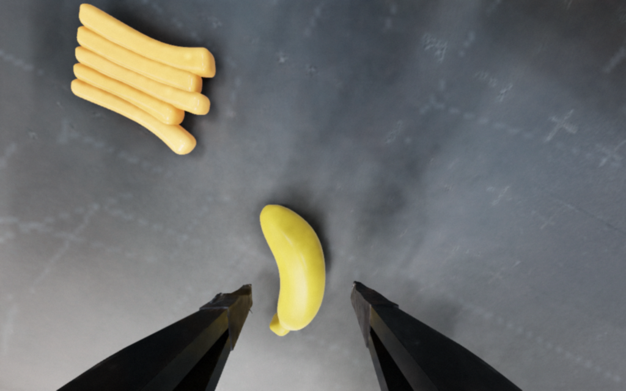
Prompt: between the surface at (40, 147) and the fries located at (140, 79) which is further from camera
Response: the surface at (40, 147)

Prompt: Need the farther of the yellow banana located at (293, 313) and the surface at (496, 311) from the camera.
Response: the surface at (496, 311)

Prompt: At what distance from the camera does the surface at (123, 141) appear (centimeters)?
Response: 12.0 cm

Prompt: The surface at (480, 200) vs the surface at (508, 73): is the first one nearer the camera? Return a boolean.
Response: false

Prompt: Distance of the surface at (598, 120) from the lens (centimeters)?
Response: 11.4 cm

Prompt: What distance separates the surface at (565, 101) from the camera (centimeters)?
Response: 11.1 cm

